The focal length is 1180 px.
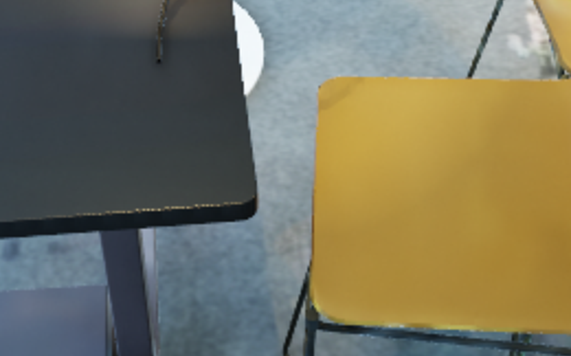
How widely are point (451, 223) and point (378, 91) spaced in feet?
0.791

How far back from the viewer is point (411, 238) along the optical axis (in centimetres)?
155.5

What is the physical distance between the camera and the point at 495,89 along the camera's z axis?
5.609 feet

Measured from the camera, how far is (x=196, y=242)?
8.134 ft

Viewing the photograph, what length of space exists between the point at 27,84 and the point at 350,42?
172.2 centimetres

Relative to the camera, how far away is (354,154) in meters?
1.639

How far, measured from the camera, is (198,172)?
118.1 cm

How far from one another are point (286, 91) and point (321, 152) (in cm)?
119.2

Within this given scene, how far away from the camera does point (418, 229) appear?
156.6 centimetres

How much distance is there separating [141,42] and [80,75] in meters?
0.084

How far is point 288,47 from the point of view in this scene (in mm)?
2912

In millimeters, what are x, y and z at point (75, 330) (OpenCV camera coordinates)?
(-365, 267, 2040)

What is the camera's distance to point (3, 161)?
119.0 centimetres

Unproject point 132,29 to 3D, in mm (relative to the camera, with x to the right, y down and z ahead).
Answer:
(-174, -169, 1339)

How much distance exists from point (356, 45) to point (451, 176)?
4.370 feet

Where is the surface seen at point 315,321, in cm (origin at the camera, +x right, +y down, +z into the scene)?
(3.6, 17.6, 146.4)

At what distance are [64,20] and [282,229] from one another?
121.7 cm

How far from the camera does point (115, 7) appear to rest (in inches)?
53.83
